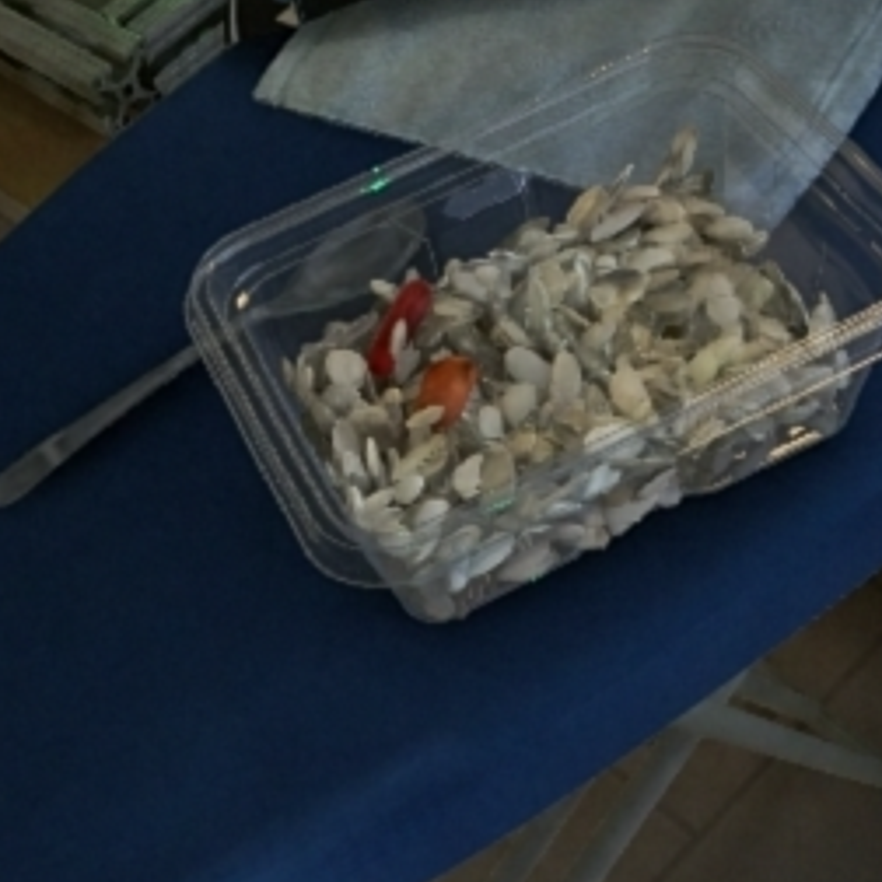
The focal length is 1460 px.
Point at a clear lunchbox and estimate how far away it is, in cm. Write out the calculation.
Location: (834, 215)
Edges: (259, 466), (876, 168)
Span in the image = √((876 − 259)² + (466 − 168)²) = 685 px
Physical span ≈ 18.5 cm
Distance from the camera = focal length × physical span / span in the image = 1460 × 18.5 / 685 = 39.4 cm
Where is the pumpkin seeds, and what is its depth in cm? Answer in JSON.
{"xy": [561, 334], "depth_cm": 42.5}
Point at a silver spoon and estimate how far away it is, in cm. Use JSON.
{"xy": [50, 449], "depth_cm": 48.0}
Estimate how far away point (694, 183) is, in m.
0.45
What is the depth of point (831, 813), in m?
1.32
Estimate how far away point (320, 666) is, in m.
0.42
